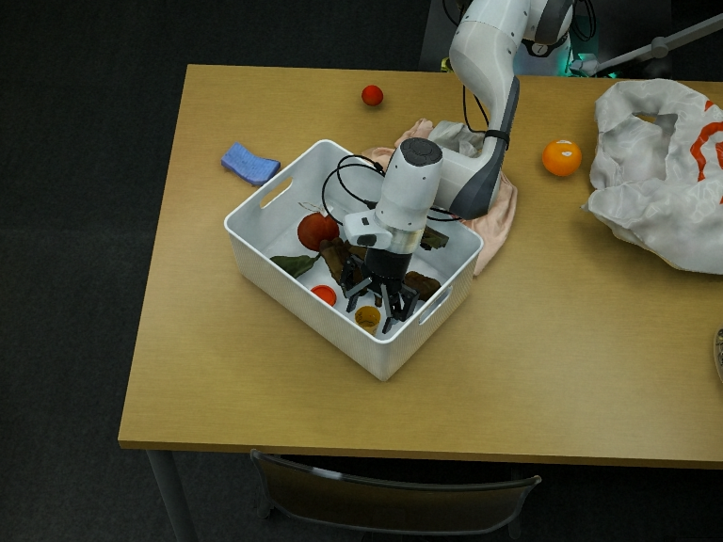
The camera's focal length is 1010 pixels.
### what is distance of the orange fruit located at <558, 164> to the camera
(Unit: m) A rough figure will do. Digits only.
2.0

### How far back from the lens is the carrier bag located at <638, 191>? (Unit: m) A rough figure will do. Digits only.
1.9

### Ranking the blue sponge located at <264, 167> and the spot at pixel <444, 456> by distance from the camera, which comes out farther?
blue sponge located at <264, 167>

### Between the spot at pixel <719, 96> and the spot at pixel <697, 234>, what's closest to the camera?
spot at pixel <697, 234>

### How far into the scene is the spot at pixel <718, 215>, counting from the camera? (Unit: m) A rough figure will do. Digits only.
1.9

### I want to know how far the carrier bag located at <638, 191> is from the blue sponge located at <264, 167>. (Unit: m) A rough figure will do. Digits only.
0.7

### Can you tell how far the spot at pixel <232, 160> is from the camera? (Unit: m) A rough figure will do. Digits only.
2.0

